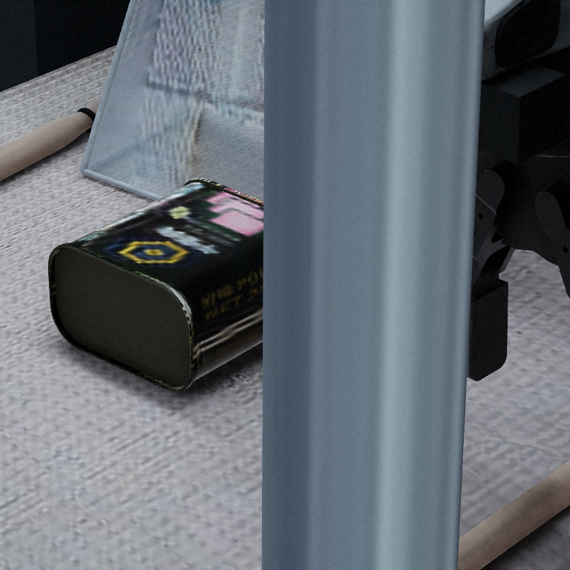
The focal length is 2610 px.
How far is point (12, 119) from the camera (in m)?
1.38
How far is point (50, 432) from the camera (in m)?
1.11
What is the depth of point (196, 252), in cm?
114.1
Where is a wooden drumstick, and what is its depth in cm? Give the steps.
Location: (50, 139)
Endpoints: (42, 125), (56, 151)
Span in pixels = √((56 - 42)² + (151 - 125)²) = 30 px
Actual span ≈ 1.5 cm
Depth = focal length · actual span / span in pixels = 2610 · 1.5 / 30 = 130.5 cm
